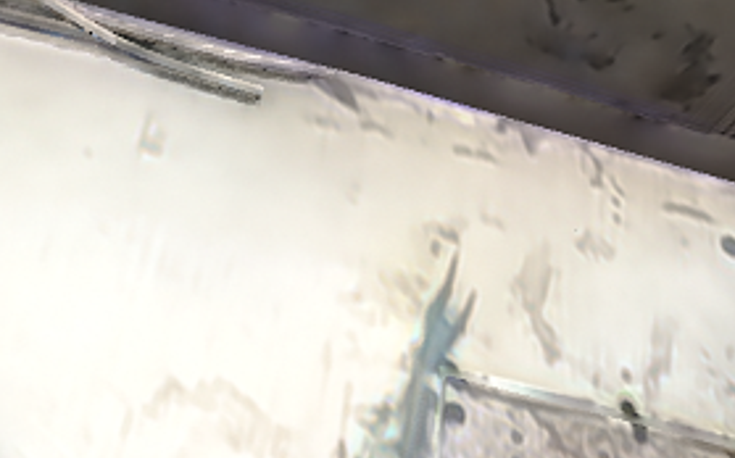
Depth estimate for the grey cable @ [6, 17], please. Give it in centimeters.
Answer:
47.6 cm.
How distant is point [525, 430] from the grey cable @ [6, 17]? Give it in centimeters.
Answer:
28.5 cm.
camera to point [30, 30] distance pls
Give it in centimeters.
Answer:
48.1 cm.
